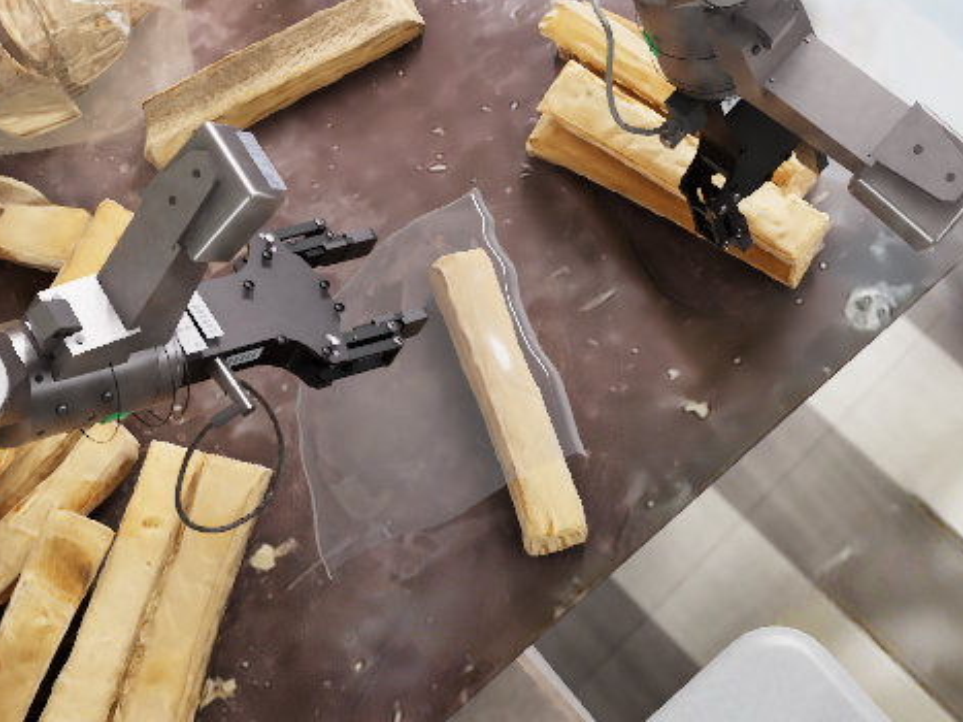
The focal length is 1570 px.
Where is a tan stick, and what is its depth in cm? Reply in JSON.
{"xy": [370, 23], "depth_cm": 97.9}
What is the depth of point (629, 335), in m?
0.92
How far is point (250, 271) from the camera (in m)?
0.82
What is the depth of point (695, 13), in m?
0.65
